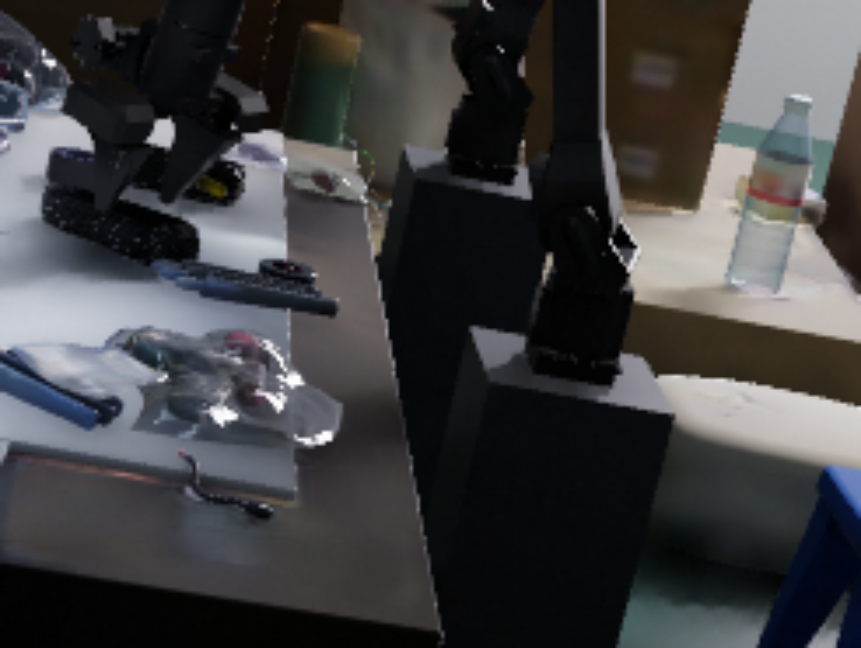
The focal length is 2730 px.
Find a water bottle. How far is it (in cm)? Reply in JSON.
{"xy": [789, 180], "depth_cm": 304.4}
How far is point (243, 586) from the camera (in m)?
1.517
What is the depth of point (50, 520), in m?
1.551
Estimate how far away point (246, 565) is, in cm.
154.8
